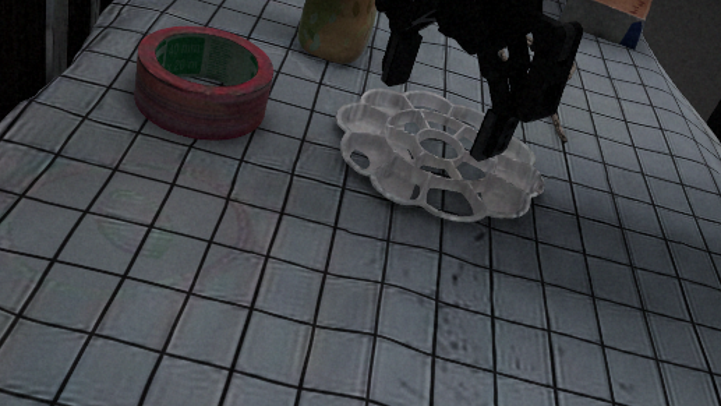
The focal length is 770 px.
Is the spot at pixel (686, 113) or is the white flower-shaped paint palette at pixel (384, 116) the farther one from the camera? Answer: spot at pixel (686, 113)
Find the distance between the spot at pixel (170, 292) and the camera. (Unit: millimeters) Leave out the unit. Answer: 453
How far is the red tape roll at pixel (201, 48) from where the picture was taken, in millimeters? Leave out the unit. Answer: 629
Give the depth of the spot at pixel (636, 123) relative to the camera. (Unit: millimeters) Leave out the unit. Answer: 789
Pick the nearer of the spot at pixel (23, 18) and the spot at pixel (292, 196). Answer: spot at pixel (292, 196)
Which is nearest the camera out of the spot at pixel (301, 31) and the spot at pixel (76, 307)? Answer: spot at pixel (76, 307)
